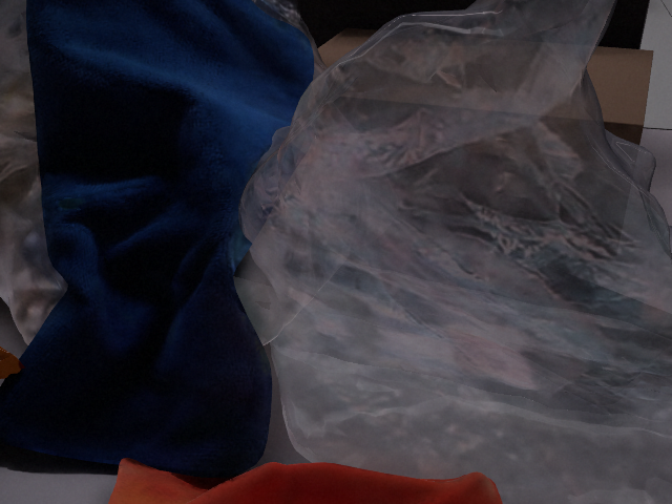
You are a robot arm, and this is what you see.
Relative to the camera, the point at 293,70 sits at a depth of 48.4 cm.
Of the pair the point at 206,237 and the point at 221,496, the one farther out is the point at 206,237.
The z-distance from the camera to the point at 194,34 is 41.9 cm.
